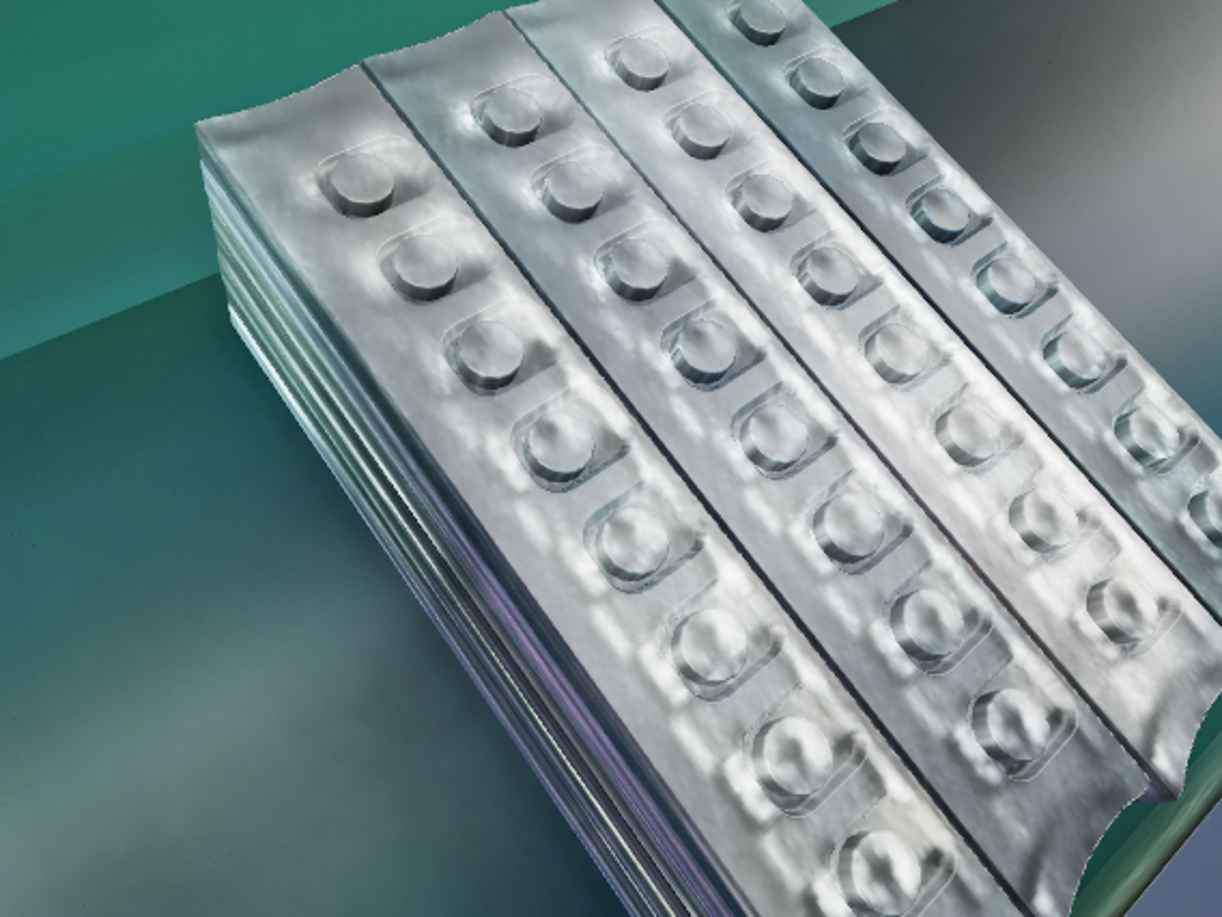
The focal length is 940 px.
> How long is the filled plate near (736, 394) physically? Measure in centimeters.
Approximately 18.3 cm
